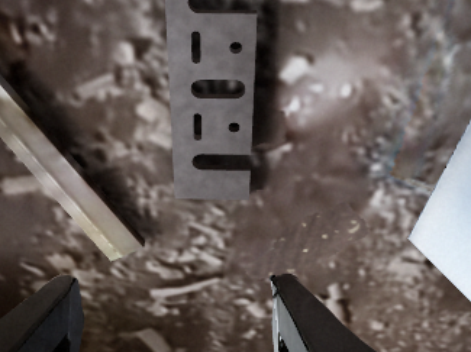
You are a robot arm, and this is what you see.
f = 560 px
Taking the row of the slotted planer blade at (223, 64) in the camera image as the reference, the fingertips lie below it.
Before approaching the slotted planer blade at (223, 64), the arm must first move 0.012 metres right and 0.040 metres up.
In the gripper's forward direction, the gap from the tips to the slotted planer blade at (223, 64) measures 0.051 metres.
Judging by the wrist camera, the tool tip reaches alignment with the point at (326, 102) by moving up.
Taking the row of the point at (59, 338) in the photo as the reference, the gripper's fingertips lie above it.
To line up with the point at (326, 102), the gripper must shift right.
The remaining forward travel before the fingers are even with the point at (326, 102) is 0.056 metres.
